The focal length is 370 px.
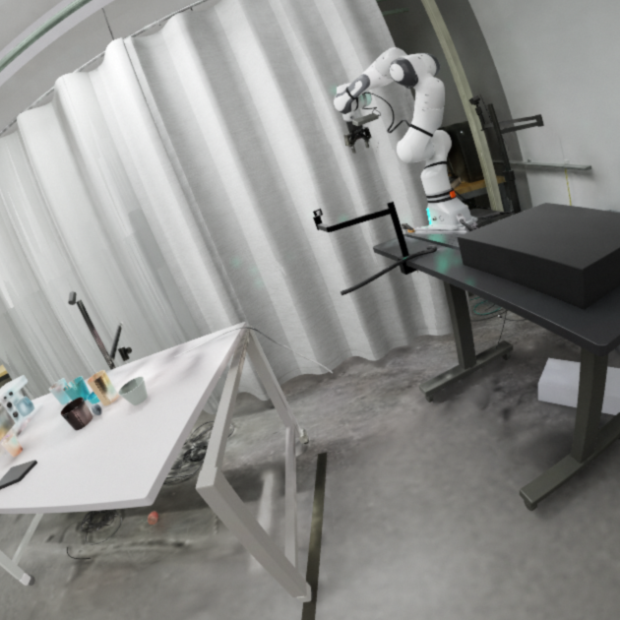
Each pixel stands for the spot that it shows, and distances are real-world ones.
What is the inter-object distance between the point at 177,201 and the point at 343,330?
4.112 ft

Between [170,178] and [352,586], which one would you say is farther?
[170,178]

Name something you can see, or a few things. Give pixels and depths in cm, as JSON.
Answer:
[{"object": "black box", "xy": [538, 260], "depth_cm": 73.4}]

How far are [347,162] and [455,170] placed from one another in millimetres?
1577

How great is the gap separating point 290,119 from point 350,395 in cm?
157.2

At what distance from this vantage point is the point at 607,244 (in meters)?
0.66

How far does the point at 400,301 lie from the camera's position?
218.6 centimetres

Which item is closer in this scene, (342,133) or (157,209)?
(342,133)

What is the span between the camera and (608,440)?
1018 mm

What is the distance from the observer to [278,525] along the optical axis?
1.41 meters

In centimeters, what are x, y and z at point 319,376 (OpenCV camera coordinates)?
(6.3, 44.2, 244.1)

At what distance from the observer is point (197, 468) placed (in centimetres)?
193.3

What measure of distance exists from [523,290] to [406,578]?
99.2 centimetres

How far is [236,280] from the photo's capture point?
2.10 meters

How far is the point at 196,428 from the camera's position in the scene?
235.8 centimetres

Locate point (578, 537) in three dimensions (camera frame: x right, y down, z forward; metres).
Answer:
(0.908, 0.739, 0.841)

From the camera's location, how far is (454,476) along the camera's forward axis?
4.354ft

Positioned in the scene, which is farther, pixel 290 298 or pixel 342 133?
pixel 290 298
